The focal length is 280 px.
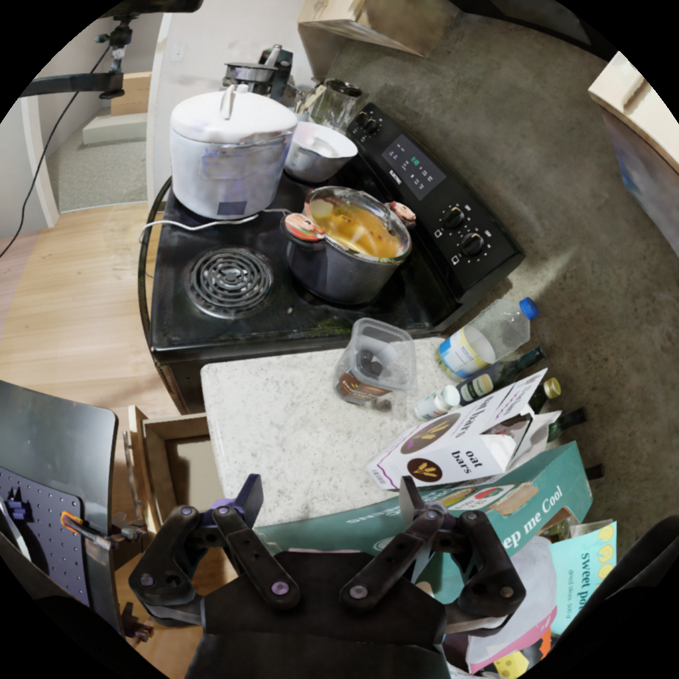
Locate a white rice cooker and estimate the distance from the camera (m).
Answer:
(233, 131), 0.336 m

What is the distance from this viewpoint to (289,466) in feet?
1.340

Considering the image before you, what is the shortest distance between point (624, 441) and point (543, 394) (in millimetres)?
227

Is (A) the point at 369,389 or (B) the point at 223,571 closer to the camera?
(A) the point at 369,389

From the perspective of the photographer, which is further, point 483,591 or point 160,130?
point 160,130

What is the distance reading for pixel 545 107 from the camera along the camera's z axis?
0.337m

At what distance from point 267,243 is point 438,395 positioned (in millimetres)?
476

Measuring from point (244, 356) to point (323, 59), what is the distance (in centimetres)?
175.5

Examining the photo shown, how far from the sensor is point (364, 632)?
4.9 centimetres

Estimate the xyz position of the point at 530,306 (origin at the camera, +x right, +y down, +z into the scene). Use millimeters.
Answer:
(363, -64, 439)

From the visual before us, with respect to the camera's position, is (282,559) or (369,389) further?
(369,389)

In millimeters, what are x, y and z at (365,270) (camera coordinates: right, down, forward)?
(43, -116, 453)

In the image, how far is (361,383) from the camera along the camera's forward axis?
415 mm

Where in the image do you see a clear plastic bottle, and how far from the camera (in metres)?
(489, 326), 0.505 metres

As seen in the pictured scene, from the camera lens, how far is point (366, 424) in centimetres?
49.8

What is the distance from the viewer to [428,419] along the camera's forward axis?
0.531 metres

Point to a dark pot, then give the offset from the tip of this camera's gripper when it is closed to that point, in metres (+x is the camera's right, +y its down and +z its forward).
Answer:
[329,281], offset (-0.012, -0.194, 0.319)

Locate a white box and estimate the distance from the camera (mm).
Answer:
(457, 447), 272 mm

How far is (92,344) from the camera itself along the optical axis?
41.06 inches

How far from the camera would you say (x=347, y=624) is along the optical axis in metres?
0.053

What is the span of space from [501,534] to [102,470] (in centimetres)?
52.0
